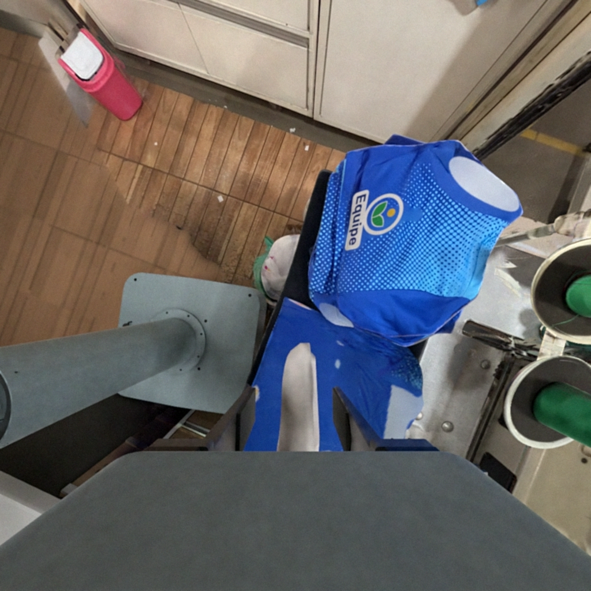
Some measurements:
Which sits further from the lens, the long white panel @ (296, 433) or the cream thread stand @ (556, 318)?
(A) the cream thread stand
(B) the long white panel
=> A
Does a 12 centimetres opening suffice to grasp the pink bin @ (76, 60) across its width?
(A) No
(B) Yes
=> A
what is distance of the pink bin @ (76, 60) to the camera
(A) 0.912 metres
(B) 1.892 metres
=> A
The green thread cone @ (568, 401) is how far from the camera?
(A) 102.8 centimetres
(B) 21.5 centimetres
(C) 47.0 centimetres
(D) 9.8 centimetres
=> B
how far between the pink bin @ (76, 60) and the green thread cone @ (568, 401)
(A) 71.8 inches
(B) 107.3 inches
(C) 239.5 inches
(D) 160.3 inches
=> A
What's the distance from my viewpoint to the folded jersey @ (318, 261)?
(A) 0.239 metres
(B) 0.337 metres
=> B
